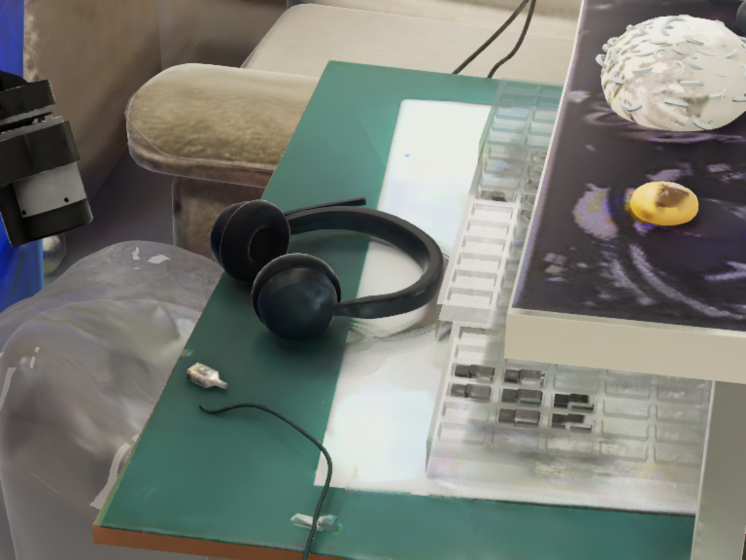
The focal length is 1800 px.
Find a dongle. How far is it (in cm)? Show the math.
Position in the image: (457, 389)
Opposite edges: (450, 388), (491, 392)
Size in the image = sqrt((491 - 450)^2 + (392 - 388)^2) = 41 px
Actual size ≈ 2.9 cm
Depth = focal length * actual size / size in the image = 1800 * 2.9 / 41 = 127.3 cm
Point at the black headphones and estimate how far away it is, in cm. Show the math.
Position in the image: (256, 229)
Opposite edges: (225, 271), (445, 265)
Size in the image = sqrt((445 - 225)^2 + (271 - 265)^2) = 220 px
Actual size ≈ 17.9 cm
Depth = focal length * actual size / size in the image = 1800 * 17.9 / 220 = 146.5 cm
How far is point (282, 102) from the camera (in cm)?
215.8
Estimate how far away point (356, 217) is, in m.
1.53
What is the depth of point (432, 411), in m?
1.34
